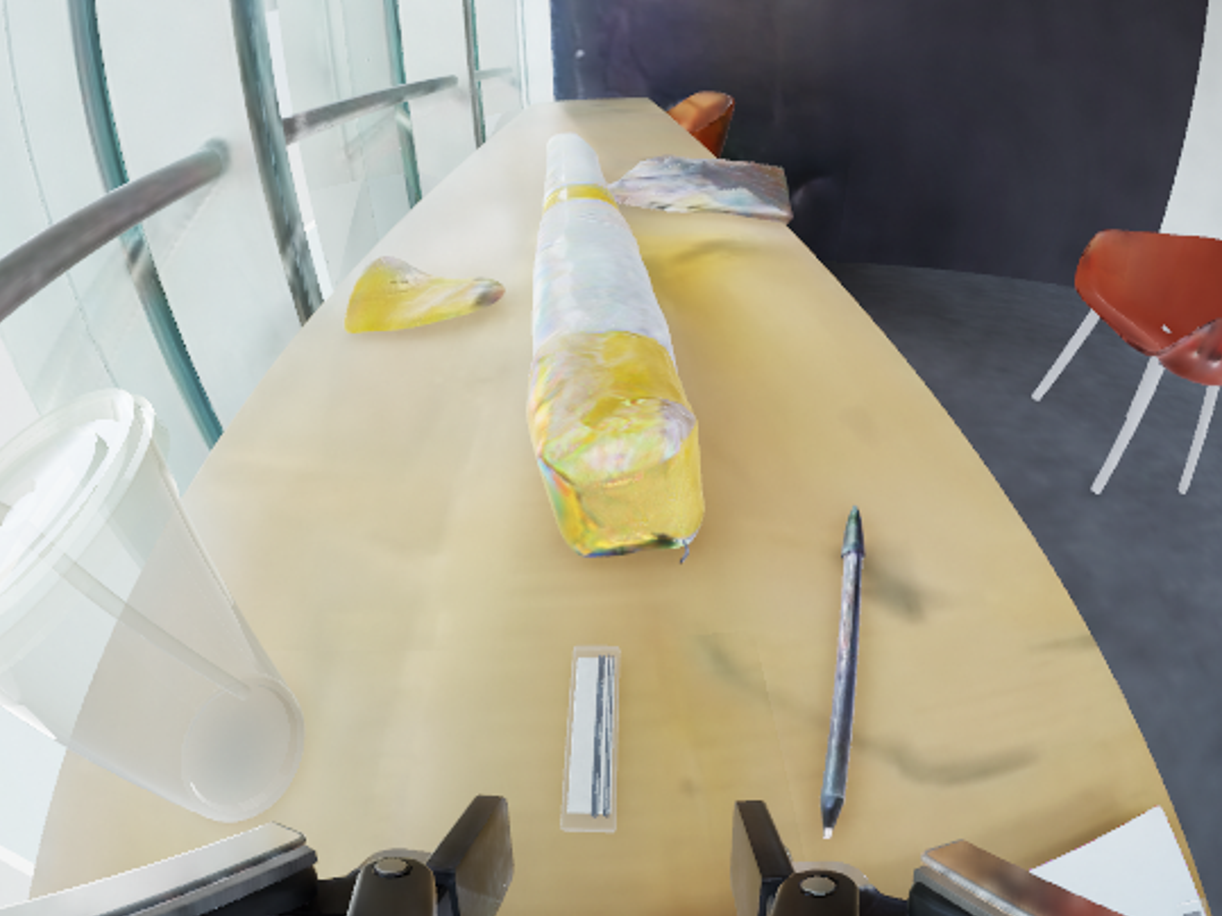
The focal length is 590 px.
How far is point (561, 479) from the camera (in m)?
0.203
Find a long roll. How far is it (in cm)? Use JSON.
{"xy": [615, 422], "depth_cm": 20.2}
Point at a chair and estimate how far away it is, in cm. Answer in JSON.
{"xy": [1214, 334], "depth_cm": 92.5}
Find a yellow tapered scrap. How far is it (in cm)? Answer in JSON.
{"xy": [409, 289], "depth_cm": 40.3}
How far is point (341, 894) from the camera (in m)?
0.066
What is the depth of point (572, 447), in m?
0.201
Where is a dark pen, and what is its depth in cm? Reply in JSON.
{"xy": [853, 561], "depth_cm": 22.5}
